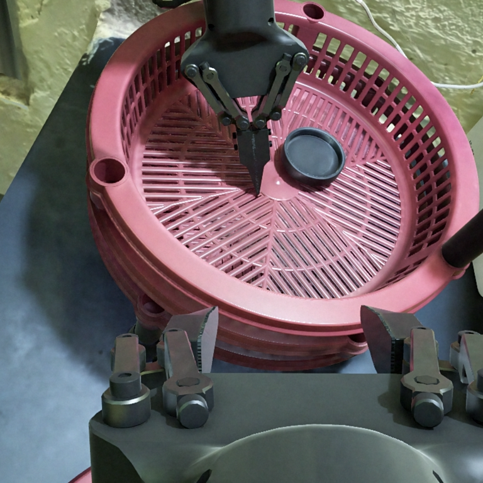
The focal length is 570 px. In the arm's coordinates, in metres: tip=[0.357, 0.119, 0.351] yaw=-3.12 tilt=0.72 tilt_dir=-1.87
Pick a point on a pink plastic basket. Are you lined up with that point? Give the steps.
Pink plastic basket: pixel (202, 282)
Spot straight below the gripper: (191, 435)
Offset right in the image ≈ -0.021 m
Offset up in the image ≈ 0.062 m
Image right, in the arm's axes = (cos(yaw), sin(yaw)) = (cos(-3.12), sin(-3.12)) = (-1.000, -0.022)
Image up, in the arm's axes = (-sin(yaw), cos(yaw)) = (0.022, -1.000)
Move = offset right * image right + offset up * image up = -0.021 * (-1.000, -0.022) + 0.062 * (0.022, -1.000) = (0.022, -0.062) m
New position = tip + move = (0.357, 0.119) + (0.022, -0.062) = (0.379, 0.057) m
Distance to move = sqrt(0.022^2 + (-0.062)^2) = 0.066 m
Lined up (within 0.02 m)? 0.066 >= 0.02, so no
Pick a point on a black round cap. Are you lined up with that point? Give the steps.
Black round cap: pixel (320, 153)
Spot straight below the gripper: (191, 435)
Offset right in the image ≈ 0.084 m
Offset up in the image ≈ 0.220 m
Image right, in the arm's axes = (cos(yaw), sin(yaw)) = (cos(-3.12), sin(-3.12)) = (-1.000, -0.022)
Image up, in the arm's axes = (-sin(yaw), cos(yaw)) = (0.022, -1.000)
Move = offset right * image right + offset up * image up = 0.084 * (-1.000, -0.022) + 0.220 * (0.022, -1.000) = (-0.079, -0.222) m
New position = tip + move = (0.357, 0.119) + (-0.079, -0.222) = (0.278, -0.103) m
Distance to move = sqrt((-0.079)^2 + (-0.222)^2) = 0.236 m
Lined up (within 0.02 m)? 0.236 >= 0.02, so no
